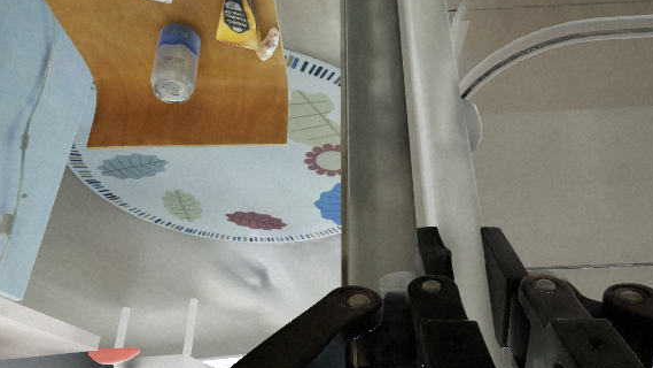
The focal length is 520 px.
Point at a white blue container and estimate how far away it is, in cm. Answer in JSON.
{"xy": [178, 82], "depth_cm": 80.1}
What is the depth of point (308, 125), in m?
2.005
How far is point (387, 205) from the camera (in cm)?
21.6
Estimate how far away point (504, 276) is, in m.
0.138
